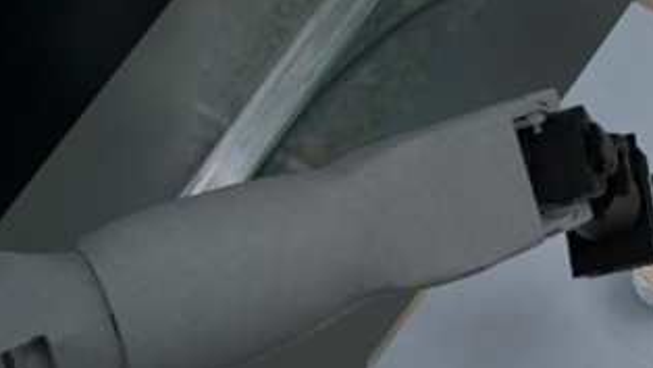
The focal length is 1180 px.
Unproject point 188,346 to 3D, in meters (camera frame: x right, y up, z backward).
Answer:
(-0.074, -0.088, -0.638)

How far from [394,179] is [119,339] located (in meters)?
0.18

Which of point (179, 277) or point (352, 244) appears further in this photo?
point (352, 244)

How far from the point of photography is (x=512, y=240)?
72.3 centimetres

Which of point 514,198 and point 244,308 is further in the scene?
point 514,198

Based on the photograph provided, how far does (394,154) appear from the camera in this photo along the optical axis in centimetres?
69.4

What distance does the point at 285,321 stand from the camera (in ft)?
2.18

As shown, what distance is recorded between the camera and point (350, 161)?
712mm

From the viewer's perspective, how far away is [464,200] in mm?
708

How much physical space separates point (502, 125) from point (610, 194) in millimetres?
131

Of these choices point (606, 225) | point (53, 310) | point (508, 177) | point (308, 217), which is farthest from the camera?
point (606, 225)

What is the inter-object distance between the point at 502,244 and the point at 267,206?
0.498 ft

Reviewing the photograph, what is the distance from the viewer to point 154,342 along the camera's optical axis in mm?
630

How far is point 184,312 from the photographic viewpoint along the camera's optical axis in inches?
24.91

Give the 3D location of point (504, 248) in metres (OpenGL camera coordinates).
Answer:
(0.109, -0.040, -0.719)

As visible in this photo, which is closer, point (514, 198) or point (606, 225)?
point (514, 198)

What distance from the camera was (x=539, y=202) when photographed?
0.77 m

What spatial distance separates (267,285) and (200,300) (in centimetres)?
3.9

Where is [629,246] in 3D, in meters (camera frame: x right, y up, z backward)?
(0.225, -0.046, -0.865)

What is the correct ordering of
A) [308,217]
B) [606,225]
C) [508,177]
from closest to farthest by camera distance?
[308,217], [508,177], [606,225]

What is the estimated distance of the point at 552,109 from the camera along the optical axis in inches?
30.28

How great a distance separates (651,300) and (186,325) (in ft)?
1.87

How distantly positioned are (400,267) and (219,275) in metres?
0.11
